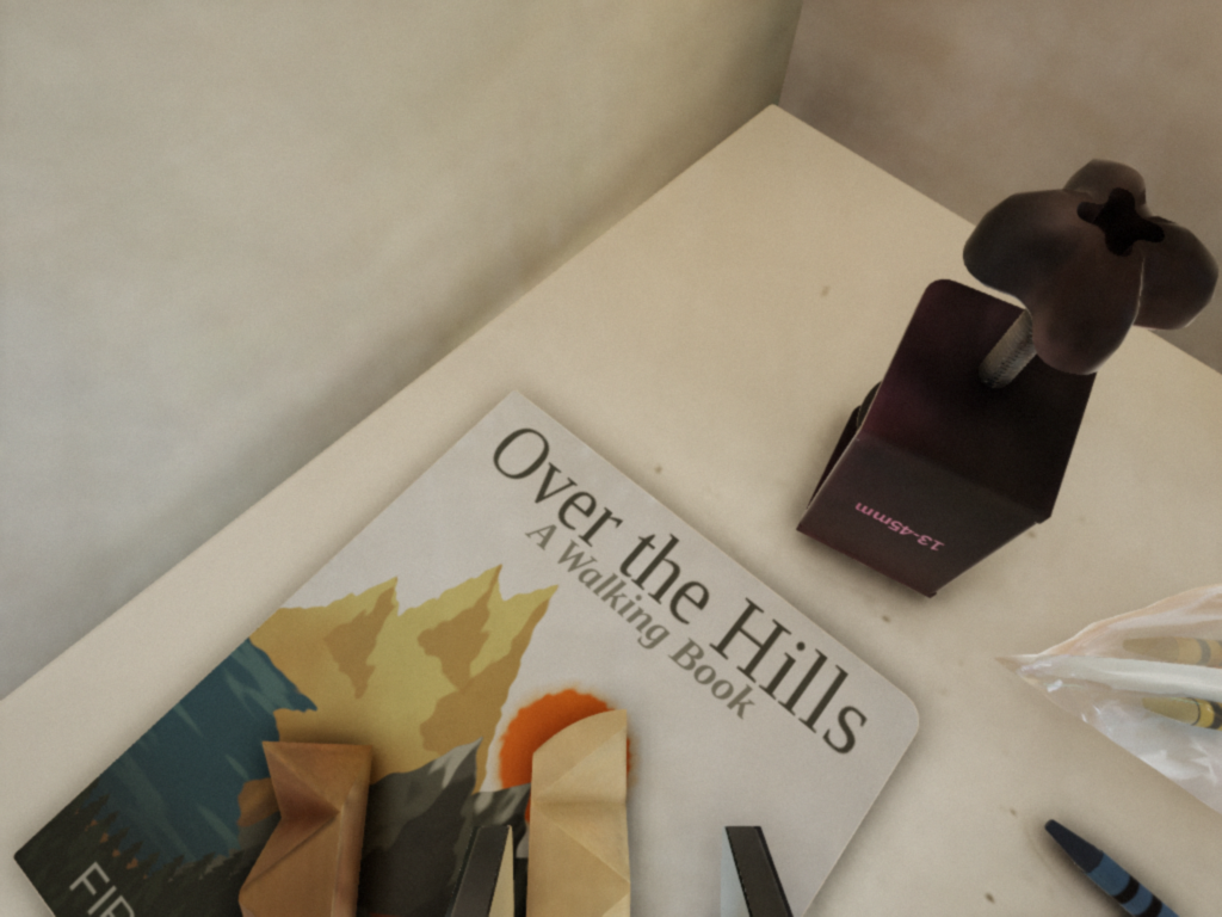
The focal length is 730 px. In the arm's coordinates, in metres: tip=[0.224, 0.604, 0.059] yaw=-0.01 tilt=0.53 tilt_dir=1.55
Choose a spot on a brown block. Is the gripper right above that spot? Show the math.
Brown block: at (320, 793)
Going straight down, the gripper lands at: (616, 863)
Offset right in the image ≈ -0.068 m
Offset up in the image ≈ 0.013 m
Image right, in the arm's axes = (cos(yaw), sin(yaw)) = (cos(-0.01), sin(-0.01)) = (1.000, -0.010)
Image up, in the arm's axes = (-sin(yaw), cos(yaw)) = (0.010, 1.000)
Move = offset right × image right + offset up × image up = -0.068 × (1.000, -0.010) + 0.013 × (0.010, 1.000) = (-0.068, 0.014) m
New position = tip + move = (0.224, 0.604) + (-0.068, 0.014) = (0.156, 0.618) m
Distance to move = √((-0.068)² + 0.014²) = 0.069 m
Lined up (within 0.02 m)? 0.069 ≥ 0.02, so no
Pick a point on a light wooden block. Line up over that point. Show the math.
Light wooden block: at (587, 859)
Going straight down, the gripper lands at: (616, 863)
Offset right in the image ≈ -0.006 m
Offset up in the image ≈ 0.000 m
Image right, in the arm's axes = (cos(yaw), sin(yaw)) = (cos(-0.01), sin(-0.01)) = (1.000, -0.010)
Image up, in the arm's axes = (-sin(yaw), cos(yaw)) = (0.010, 1.000)
Move = offset right × image right + offset up × image up = -0.006 × (1.000, -0.010) + 0.000 × (0.010, 1.000) = (-0.006, 0.000) m
New position = tip + move = (0.224, 0.604) + (-0.006, 0.000) = (0.218, 0.604) m
Distance to move = √((-0.006)² + 0.000²) = 0.006 m
Lined up before the move (within 0.02 m)? 0.006 < 0.02, so yes
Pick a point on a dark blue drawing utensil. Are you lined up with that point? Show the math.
Dark blue drawing utensil: at (1128, 890)
Going straight down, the gripper lands at: (616, 863)
Offset right in the image ≈ 0.132 m
Offset up in the image ≈ -0.008 m
Image right, in the arm's axes = (cos(yaw), sin(yaw)) = (cos(-0.01), sin(-0.01)) = (1.000, -0.010)
Image up, in the arm's axes = (-sin(yaw), cos(yaw)) = (0.010, 1.000)
Move = offset right × image right + offset up × image up = 0.132 × (1.000, -0.010) + (-0.008) × (0.010, 1.000) = (0.132, -0.009) m
New position = tip + move = (0.224, 0.604) + (0.132, -0.009) = (0.356, 0.595) m
Distance to move = √(0.132² + (-0.009)²) = 0.132 m
Lined up (within 0.02 m)? 0.132 ≥ 0.02, so no
